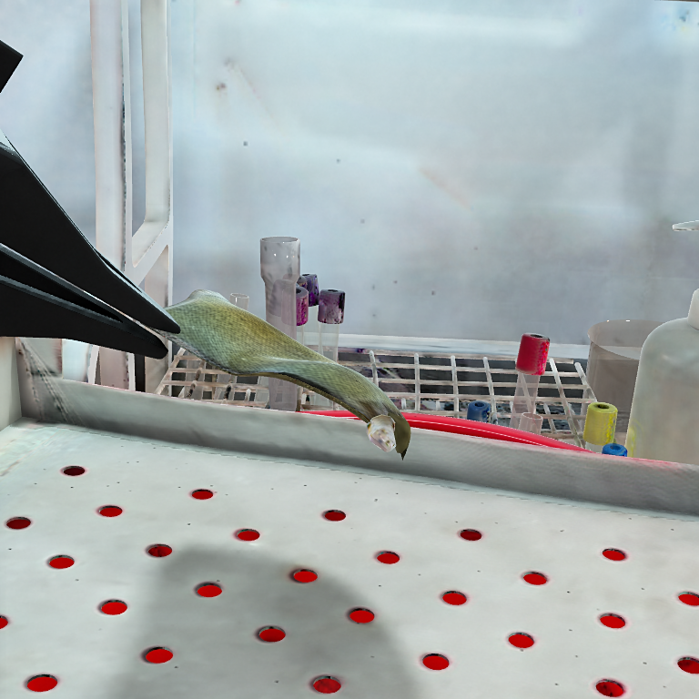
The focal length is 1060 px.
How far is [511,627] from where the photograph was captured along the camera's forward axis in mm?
344

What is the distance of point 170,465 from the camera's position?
43.4 cm

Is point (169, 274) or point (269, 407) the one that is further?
point (169, 274)

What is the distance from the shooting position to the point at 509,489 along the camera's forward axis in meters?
0.432

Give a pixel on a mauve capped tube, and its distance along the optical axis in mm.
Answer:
[329,329], 648 mm

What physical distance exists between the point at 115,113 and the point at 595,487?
11.26 inches

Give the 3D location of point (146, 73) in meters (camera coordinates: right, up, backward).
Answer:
(-0.121, 0.164, -0.633)

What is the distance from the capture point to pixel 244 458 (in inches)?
17.52

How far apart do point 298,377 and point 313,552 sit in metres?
0.109

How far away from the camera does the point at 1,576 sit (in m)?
0.352

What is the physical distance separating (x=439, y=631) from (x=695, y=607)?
0.295ft

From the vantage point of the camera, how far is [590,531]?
0.403 meters

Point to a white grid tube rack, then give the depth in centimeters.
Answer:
[438, 397], 62.3 centimeters

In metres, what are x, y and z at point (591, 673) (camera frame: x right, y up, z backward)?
(0.073, -0.098, -0.323)

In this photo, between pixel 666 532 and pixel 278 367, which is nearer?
pixel 278 367

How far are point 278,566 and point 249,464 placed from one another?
0.077 metres

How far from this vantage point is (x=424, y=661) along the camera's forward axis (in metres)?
0.499

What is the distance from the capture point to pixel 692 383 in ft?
1.768

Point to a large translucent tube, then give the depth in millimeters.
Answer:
(283,284), 560 millimeters

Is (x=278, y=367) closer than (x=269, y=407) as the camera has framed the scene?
Yes
